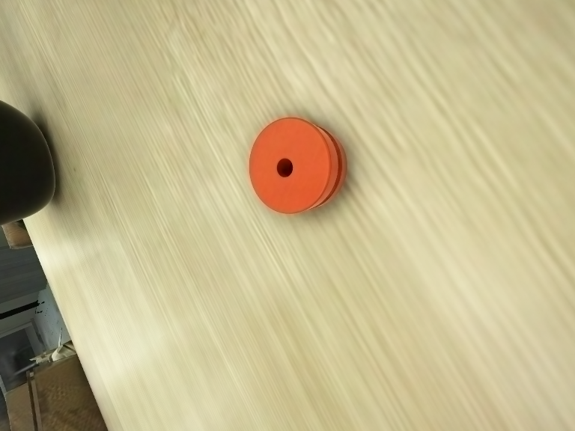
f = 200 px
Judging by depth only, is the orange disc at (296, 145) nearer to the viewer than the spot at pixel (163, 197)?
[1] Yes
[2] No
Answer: 1
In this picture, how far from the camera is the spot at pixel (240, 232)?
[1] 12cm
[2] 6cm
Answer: 1
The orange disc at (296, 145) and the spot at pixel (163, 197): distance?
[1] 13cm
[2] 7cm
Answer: 1
